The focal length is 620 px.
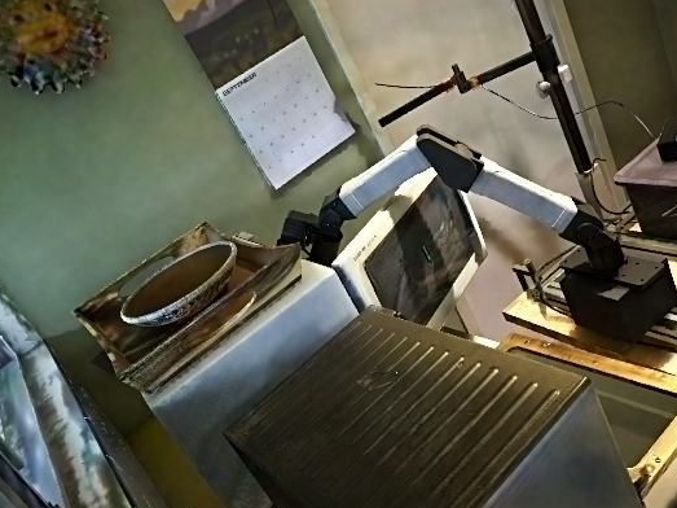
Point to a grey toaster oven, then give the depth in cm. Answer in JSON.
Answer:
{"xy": [548, 458], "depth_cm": 62.7}

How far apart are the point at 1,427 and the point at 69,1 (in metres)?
0.902

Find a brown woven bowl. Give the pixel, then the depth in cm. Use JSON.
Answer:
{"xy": [154, 303], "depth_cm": 123.6}

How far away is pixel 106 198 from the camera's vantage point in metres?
1.451

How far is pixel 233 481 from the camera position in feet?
3.335

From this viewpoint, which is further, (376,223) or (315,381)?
(376,223)

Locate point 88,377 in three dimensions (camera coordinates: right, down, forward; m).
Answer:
(-0.603, 0.298, 1.476)

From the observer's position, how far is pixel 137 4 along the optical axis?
143.7 cm

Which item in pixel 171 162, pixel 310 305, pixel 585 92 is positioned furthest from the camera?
pixel 585 92

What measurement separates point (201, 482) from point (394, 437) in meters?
0.681

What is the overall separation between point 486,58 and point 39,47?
136.4 cm

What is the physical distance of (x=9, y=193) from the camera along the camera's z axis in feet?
4.401

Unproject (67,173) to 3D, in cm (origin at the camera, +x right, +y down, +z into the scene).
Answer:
(-62.1, -18.6, 139.9)

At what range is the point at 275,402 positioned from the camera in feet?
2.907

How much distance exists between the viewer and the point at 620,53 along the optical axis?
2378 mm

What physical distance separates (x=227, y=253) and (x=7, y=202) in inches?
20.86

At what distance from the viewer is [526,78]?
2151 mm

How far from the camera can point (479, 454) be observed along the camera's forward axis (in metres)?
0.632

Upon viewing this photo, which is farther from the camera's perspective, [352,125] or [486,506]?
[352,125]
